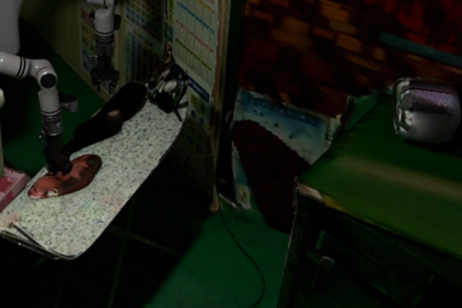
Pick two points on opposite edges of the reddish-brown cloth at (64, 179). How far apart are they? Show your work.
True size ≈ 25.5 cm
Opposite edges: (28, 196), (101, 163)
Size in the image = √((101 - 28)² + (196 - 163)²) = 80 px
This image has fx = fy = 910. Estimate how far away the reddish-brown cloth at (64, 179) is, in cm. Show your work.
Depth = focal length × true size / size in the image = 910 × 25.5 / 80 = 290.1 cm
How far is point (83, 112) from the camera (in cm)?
417.6
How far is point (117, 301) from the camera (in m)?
3.427
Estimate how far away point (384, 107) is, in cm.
301.0
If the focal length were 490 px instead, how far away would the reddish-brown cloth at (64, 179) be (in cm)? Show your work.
Depth = focal length × true size / size in the image = 490 × 25.5 / 80 = 156.2 cm
